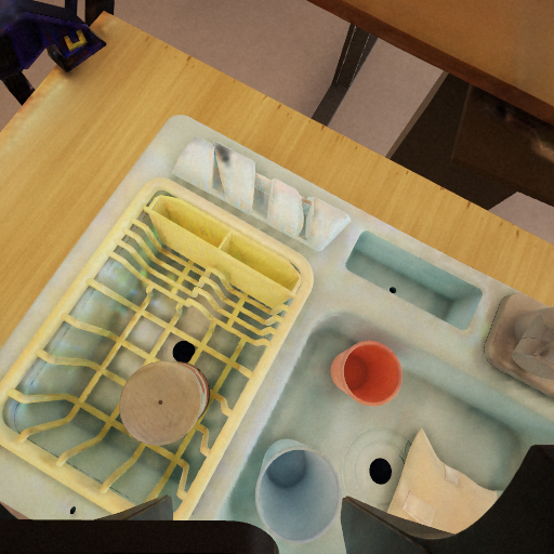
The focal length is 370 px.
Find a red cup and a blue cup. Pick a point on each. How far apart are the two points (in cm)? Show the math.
Red cup: pixel (372, 360), depth ≈ 28.3 cm
Blue cup: pixel (304, 477), depth ≈ 27.2 cm
Gap across the image ≈ 9.8 cm
Depth gap = 28.3 - 27.2 = 1.1 cm
Total distance = √(gap across the image² + depth gap²) = √(9.8² + 1.1²) = 9.9 cm
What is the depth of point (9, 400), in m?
0.22
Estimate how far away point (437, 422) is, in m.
0.29
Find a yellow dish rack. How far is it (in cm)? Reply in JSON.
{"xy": [227, 260], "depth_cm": 24.6}
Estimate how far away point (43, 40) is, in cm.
32.8
